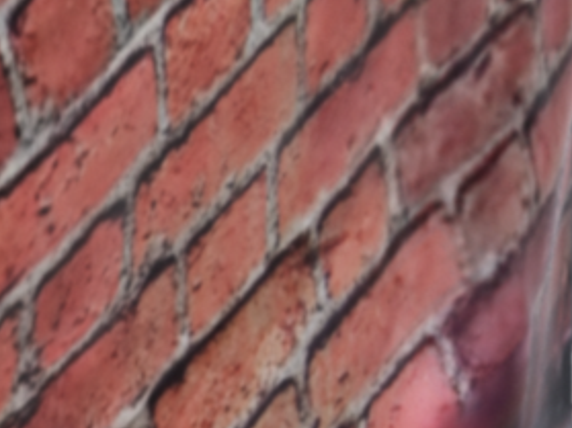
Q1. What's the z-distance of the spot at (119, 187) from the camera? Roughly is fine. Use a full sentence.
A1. Looking through the camera, the spot at (119, 187) is about 1.3 meters away.

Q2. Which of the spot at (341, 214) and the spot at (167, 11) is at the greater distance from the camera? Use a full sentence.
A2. Between the spot at (341, 214) and the spot at (167, 11), the more distant from the lens is the spot at (341, 214).

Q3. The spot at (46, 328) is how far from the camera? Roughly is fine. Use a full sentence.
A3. The picture puts the spot at (46, 328) at a depth of 1.2 meters.

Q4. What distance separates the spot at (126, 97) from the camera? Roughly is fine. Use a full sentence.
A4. The z-distance from the camera to the spot at (126, 97) is 1.2 meters.

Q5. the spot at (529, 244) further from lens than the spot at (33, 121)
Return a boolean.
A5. true

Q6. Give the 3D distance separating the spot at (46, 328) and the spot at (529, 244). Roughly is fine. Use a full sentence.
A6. A string stretched from the spot at (46, 328) to the spot at (529, 244) would measure 0.6 meters.

